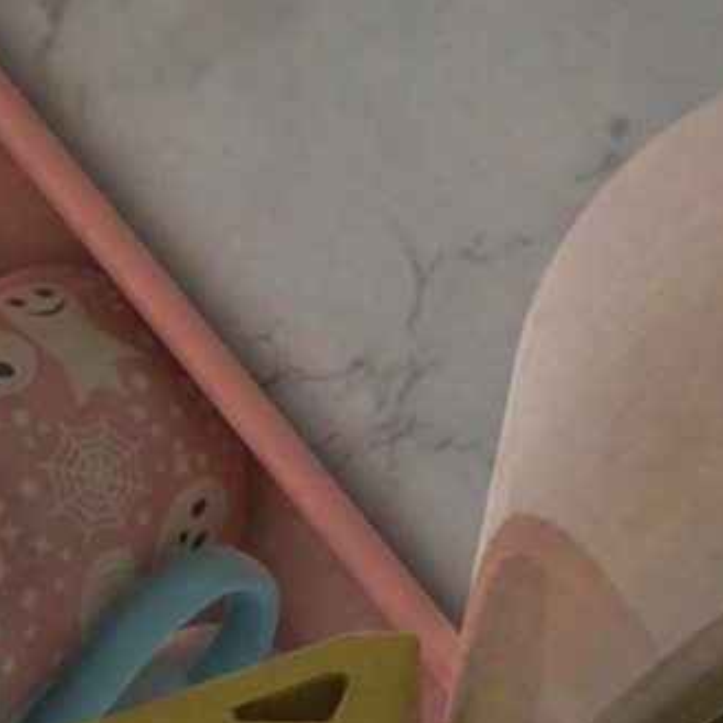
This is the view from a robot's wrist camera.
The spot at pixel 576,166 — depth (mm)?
268 mm.

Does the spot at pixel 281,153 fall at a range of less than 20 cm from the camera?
Nope.

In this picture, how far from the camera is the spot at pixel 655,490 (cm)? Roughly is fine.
8 cm.

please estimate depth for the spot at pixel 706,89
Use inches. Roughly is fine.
10 in.

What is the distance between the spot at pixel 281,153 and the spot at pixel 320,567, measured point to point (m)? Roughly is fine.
0.10 m.

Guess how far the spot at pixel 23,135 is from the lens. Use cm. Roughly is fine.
33 cm.

